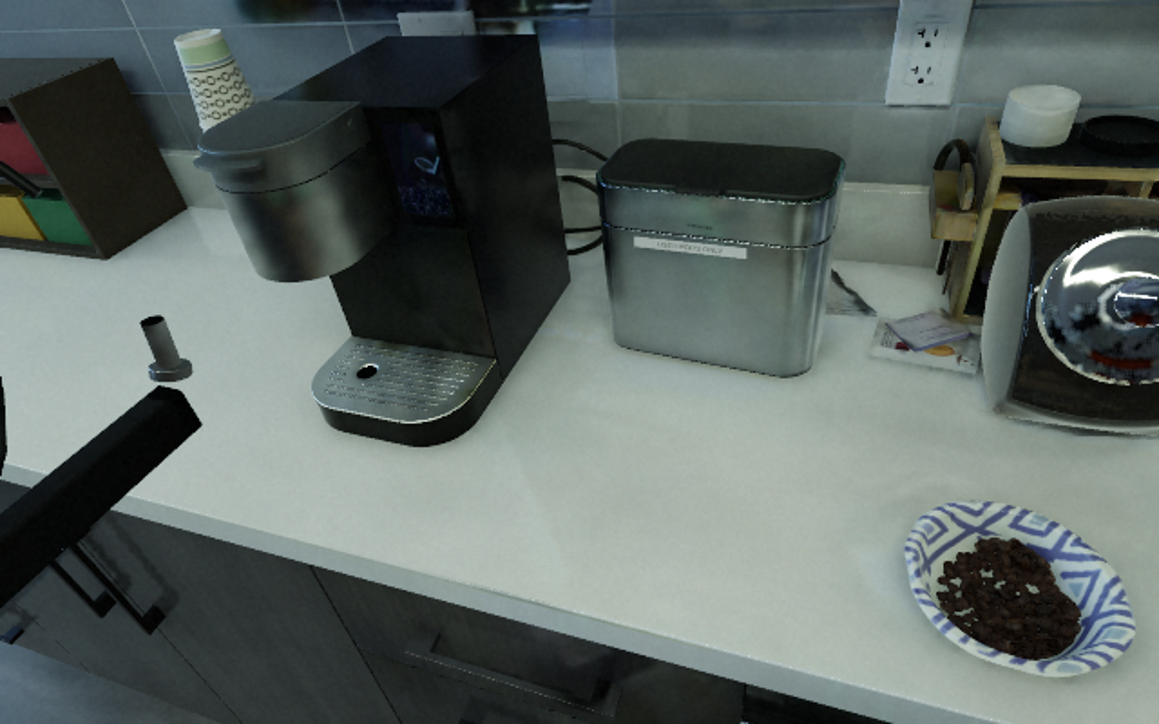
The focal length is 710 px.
What does the metallic grey bin at (x=730, y=295) measure across?
A) 17.6 in
B) 5.1 in
C) 32.6 in
D) 9.5 in
D

real length of the drip tray?
A) 8.1 in
B) 3.8 in
C) 17.6 in
A

